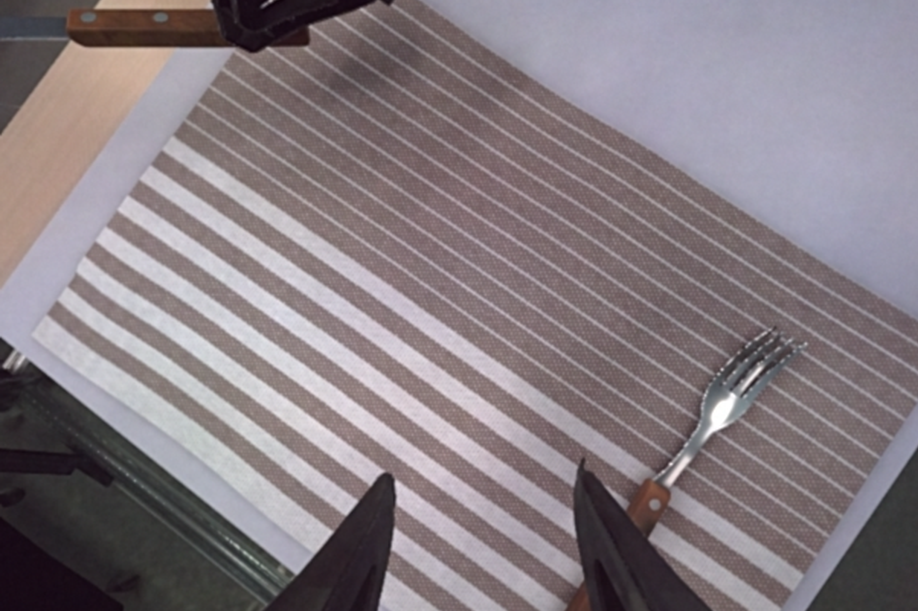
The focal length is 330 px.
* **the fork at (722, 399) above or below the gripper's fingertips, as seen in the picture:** Above.
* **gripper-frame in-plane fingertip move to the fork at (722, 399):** Right: 13.0 cm and down: 3.6 cm.
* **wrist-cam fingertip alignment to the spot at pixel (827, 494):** Right: 18.7 cm and down: 8.3 cm.
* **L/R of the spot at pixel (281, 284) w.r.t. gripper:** Left.
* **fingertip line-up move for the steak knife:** Left: 15.5 cm and up: 14.0 cm.
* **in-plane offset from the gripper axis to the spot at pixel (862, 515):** Right: 20.8 cm and down: 9.5 cm.
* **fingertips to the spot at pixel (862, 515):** 23.4 cm.
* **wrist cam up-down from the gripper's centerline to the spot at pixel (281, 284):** Up: 1.7 cm.
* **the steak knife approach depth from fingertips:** 11.8 cm.
